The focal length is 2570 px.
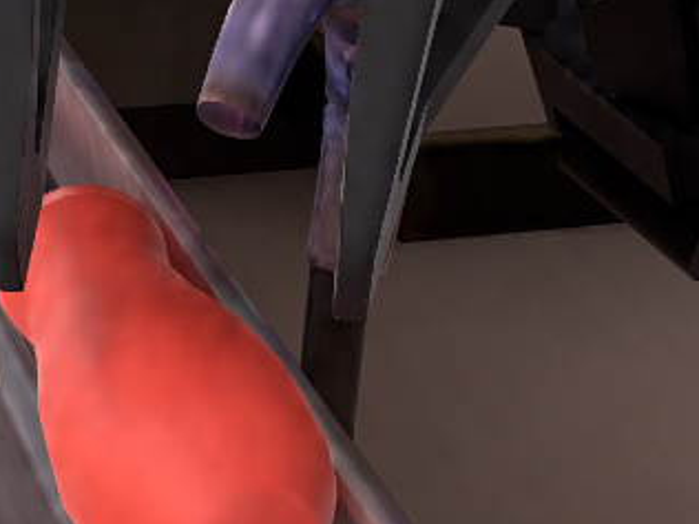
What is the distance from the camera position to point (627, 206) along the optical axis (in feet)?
4.038

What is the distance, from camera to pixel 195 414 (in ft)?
0.859

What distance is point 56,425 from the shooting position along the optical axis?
0.277 metres

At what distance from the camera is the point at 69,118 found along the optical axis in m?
0.375

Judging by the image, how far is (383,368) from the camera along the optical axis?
2.095 m

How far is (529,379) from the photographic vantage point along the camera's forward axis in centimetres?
209.6

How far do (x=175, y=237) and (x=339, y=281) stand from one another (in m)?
0.065

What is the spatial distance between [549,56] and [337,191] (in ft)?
1.567

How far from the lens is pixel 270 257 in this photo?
2268mm

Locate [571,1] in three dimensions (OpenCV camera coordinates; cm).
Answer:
(9.8, -11.5, 114.6)

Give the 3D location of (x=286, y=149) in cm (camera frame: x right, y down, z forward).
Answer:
(-6.0, -10.8, 246.8)

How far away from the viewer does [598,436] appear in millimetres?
2018

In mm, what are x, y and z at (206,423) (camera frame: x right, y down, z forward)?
(-14, 16, 261)

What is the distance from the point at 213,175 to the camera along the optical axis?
2.404 m
